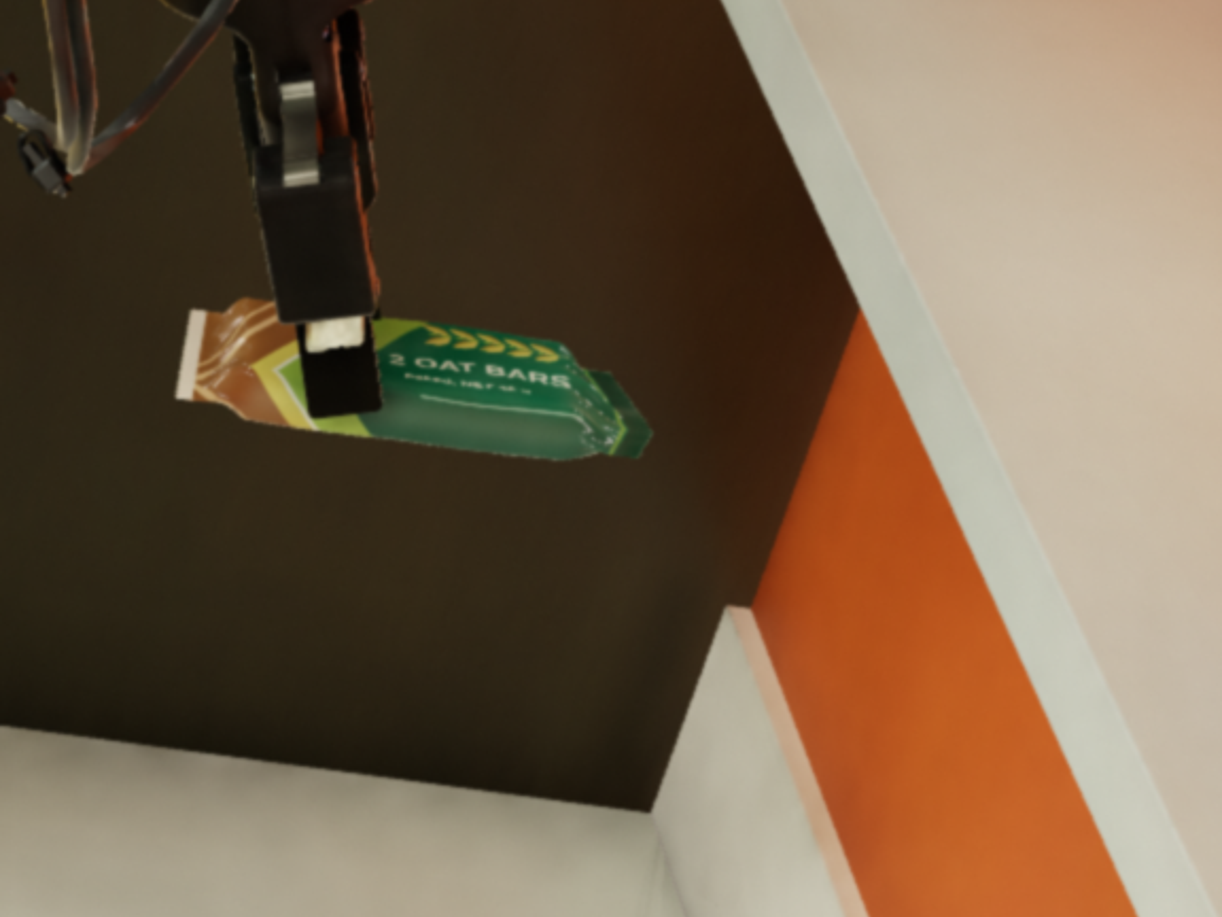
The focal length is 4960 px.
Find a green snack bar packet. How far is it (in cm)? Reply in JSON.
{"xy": [484, 404], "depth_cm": 138.9}
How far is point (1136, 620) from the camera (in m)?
1.231
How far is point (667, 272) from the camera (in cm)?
191.3
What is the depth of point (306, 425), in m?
1.384
